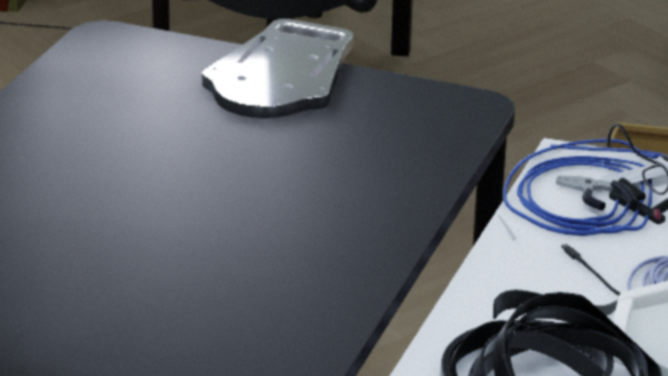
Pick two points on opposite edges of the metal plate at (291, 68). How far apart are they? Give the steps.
Real size ≈ 17.5 cm
Opposite edges: (220, 59), (337, 79)
Size in the image = √((337 − 220)² + (79 − 59)²) = 119 px
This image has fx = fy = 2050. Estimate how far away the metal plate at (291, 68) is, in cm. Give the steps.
Depth = focal length × real size ÷ size in the image = 2050 × 17.5 ÷ 119 = 301.5 cm
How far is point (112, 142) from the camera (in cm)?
277.9
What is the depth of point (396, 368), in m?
2.377
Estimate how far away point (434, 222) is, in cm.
262.1
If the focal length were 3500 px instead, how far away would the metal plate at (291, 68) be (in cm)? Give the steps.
Depth = focal length × real size ÷ size in the image = 3500 × 17.5 ÷ 119 = 514.7 cm
